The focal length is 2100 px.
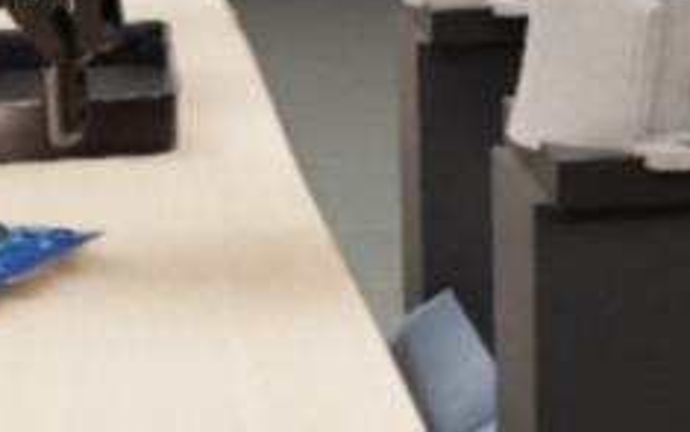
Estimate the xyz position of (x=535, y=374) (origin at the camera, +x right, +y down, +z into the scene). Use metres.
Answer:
(0.104, 0.086, 1.141)

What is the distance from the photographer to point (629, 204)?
110.6 cm

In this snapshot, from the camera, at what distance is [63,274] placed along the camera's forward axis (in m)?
1.011

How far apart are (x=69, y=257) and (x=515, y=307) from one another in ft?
0.926

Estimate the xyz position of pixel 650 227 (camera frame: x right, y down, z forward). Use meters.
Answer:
(0.163, 0.006, 1.126)

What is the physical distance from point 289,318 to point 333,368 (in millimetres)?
73

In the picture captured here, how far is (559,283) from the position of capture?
1.129 metres

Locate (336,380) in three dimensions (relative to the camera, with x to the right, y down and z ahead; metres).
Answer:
(-0.004, 0.066, 0.848)

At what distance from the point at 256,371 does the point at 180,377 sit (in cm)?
3.1

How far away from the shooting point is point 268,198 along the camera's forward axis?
3.746 feet

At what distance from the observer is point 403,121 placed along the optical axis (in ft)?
5.633

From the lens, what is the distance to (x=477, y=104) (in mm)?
1615

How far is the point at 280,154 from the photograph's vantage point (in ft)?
4.079

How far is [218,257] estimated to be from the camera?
1.032 meters

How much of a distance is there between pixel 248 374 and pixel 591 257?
32.2 centimetres

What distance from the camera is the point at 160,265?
1.020 metres
